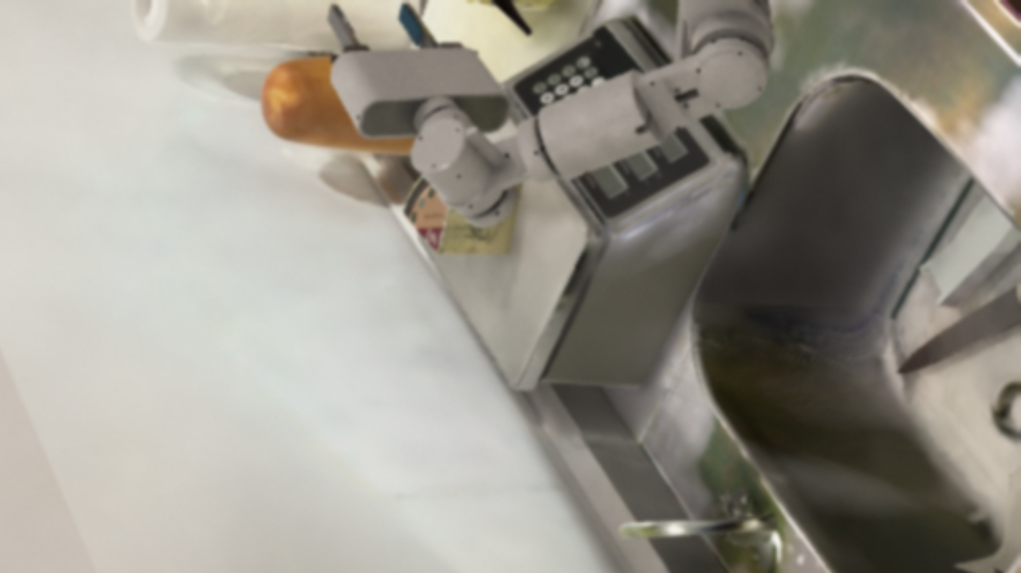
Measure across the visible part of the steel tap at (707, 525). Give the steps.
Actual size ≈ 15.5 cm
Endpoints: (619, 531), (776, 522)
Size in the image = √((776 − 619)² + (531 − 522)²) = 157 px
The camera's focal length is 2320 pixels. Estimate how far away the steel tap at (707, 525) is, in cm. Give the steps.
Depth = focal length × actual size ÷ size in the image = 2320 × 15.5 ÷ 157 = 229.0 cm
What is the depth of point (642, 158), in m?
2.498
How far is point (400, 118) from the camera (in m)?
2.271
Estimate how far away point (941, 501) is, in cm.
250.0
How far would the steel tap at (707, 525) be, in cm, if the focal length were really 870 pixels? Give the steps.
Depth = focal length × actual size ÷ size in the image = 870 × 15.5 ÷ 157 = 85.9 cm
